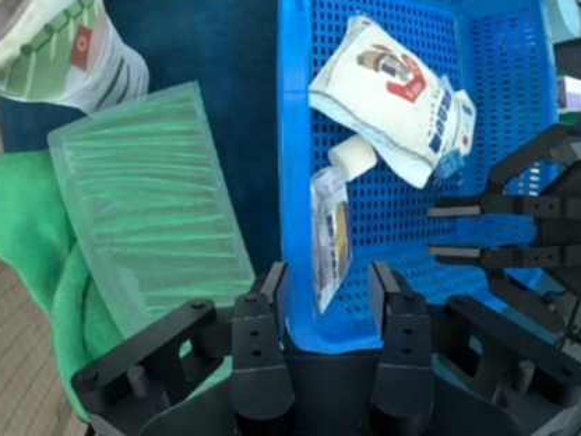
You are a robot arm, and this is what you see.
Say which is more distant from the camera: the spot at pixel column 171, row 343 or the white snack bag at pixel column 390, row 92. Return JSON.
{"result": "white snack bag at pixel column 390, row 92"}
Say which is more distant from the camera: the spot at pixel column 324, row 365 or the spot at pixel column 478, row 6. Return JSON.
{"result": "spot at pixel column 478, row 6"}
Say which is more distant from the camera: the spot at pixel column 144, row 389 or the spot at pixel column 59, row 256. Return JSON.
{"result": "spot at pixel column 59, row 256"}
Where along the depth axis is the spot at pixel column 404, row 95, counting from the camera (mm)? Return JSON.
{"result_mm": 230}
